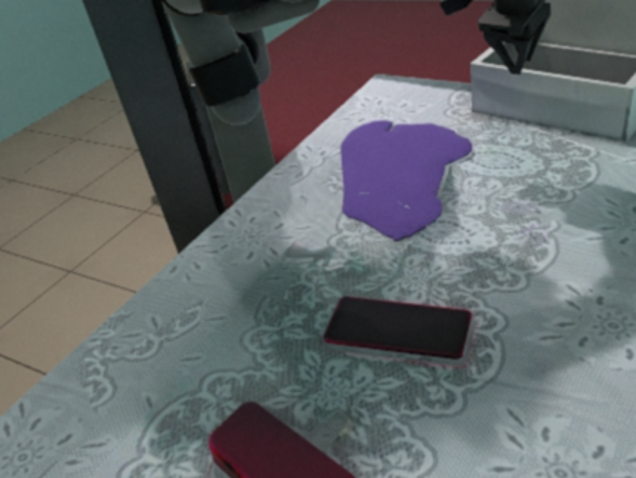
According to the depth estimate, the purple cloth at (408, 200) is 99.8 cm from the camera.
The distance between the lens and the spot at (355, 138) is 118.2 cm.
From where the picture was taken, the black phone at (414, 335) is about 76.4 cm away.
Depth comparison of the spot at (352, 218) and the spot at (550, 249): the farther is the spot at (352, 218).
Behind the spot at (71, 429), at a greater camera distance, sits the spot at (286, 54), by 205.0 cm.
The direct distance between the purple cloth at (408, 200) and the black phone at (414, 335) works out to 29.1 cm.
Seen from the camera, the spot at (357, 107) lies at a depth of 130.6 cm.
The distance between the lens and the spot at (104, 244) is 246.4 cm.
